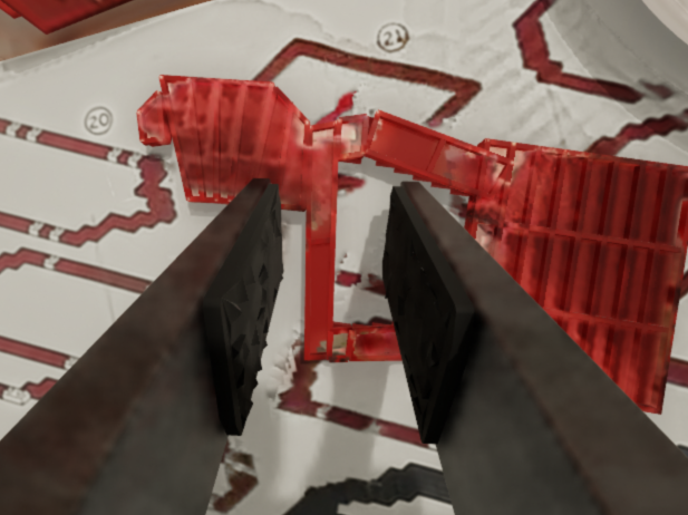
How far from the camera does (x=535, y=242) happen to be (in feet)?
0.27

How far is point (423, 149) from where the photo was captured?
8.1cm

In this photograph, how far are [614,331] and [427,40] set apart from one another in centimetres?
8.3

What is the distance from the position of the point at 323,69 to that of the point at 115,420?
0.09 metres

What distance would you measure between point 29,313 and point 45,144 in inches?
1.77

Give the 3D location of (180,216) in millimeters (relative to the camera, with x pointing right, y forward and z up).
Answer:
(-43, 83, 11)

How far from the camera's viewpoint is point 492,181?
82mm

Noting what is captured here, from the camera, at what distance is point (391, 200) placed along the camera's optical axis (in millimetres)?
72

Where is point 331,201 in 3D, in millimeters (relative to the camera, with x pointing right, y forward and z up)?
(-3, 79, 14)

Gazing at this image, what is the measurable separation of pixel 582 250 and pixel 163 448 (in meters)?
0.09

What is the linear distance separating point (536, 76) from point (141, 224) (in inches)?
4.25

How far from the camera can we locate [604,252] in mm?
82

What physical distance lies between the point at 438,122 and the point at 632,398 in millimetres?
78

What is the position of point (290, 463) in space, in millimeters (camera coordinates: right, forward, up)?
(-14, 87, -52)

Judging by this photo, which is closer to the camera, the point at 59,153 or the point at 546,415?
the point at 546,415

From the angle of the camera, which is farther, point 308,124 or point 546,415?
point 308,124

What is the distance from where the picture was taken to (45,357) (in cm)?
8.3

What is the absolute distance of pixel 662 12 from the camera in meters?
0.08

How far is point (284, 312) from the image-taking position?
0.280 feet

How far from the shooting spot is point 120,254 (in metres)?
0.08
